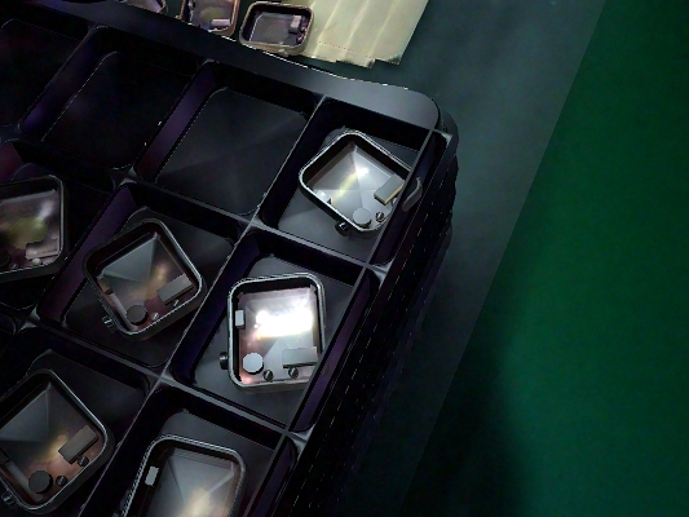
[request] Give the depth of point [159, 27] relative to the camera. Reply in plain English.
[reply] Somewhere near 35.8 cm.
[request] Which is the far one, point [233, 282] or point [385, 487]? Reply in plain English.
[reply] Point [385, 487].
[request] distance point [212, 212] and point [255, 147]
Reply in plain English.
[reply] Roughly 4.4 cm.
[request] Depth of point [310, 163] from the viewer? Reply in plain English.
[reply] Depth: 32.2 cm.
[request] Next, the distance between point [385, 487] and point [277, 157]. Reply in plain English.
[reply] Estimated: 16.6 cm.
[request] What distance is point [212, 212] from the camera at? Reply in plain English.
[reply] 30.9 cm.
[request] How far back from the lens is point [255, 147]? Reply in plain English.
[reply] Estimated at 33.9 cm.
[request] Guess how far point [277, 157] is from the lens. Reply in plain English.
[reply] 33.6 cm.
